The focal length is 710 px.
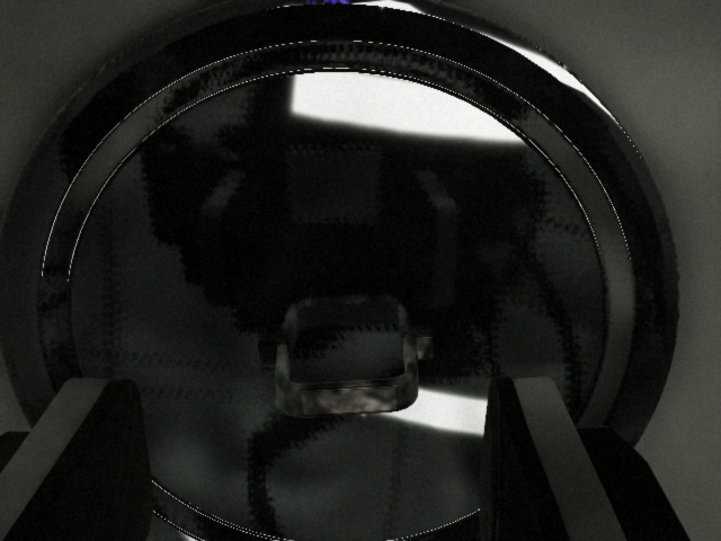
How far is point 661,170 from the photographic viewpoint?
0.101 metres

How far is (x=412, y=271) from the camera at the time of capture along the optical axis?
0.339 feet

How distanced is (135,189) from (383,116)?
36mm

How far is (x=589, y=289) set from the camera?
106 millimetres

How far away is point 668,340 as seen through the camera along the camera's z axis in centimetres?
10.6

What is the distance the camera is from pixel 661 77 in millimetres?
95

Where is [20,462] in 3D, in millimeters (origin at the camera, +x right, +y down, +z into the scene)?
(-30, 17, 62)

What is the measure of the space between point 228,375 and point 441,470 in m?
0.039

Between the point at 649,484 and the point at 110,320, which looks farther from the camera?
the point at 110,320

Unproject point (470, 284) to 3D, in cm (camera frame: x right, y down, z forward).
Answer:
(1.6, 0.2, 10.5)

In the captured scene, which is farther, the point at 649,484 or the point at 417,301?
the point at 417,301

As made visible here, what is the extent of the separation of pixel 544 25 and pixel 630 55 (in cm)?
1.2

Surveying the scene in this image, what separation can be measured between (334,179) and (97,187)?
33mm

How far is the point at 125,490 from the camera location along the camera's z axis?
0.244 feet

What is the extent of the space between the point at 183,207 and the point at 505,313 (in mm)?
50

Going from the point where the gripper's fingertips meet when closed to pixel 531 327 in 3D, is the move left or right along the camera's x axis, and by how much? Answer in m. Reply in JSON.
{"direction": "right", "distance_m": 0.032}

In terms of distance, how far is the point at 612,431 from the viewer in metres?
0.071

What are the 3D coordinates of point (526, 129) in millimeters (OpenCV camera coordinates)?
(22, -19, 96)

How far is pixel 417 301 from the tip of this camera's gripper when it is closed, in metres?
0.030

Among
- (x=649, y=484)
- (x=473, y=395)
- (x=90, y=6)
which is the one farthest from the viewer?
(x=473, y=395)

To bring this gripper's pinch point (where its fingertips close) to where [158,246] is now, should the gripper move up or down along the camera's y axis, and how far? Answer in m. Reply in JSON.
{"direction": "up", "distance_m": 0.022}

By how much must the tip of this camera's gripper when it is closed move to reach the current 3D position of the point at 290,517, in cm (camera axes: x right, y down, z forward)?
(-0.7, 2.4, 3.9)

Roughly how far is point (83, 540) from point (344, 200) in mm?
54

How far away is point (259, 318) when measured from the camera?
106 millimetres

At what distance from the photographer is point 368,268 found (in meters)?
0.103

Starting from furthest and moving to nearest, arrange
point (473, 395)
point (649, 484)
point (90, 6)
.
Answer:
1. point (473, 395)
2. point (90, 6)
3. point (649, 484)

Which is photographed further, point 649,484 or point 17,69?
point 17,69
